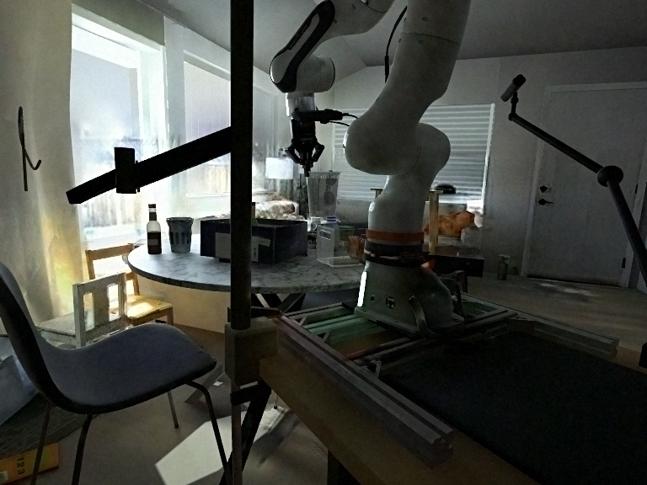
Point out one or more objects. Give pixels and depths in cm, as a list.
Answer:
- plastic tub [319,200]: 113.4 cm
- grey party cup [183,242]: 130.3 cm
- chair [80,371]: 106.0 cm

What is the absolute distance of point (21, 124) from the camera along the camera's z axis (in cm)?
63.9

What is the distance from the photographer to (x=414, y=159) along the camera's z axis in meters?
0.70

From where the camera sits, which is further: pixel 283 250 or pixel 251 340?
pixel 283 250

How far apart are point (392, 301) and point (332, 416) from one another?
0.915 feet

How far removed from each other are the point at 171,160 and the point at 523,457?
59.8cm

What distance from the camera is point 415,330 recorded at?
0.64 meters

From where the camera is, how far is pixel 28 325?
0.77m

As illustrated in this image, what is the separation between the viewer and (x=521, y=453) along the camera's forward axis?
39.8 centimetres

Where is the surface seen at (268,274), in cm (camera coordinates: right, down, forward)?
(-16.0, 9.4, 106.2)

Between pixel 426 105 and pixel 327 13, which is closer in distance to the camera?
pixel 426 105

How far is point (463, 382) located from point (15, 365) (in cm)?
187.8

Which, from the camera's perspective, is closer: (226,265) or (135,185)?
(135,185)

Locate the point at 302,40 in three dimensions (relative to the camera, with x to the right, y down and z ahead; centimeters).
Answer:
(-4.9, -47.4, 85.9)

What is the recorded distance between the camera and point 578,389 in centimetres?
53.2

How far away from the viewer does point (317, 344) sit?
0.61 meters

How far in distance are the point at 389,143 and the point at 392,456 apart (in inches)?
18.87

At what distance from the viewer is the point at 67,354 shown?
44.26 inches
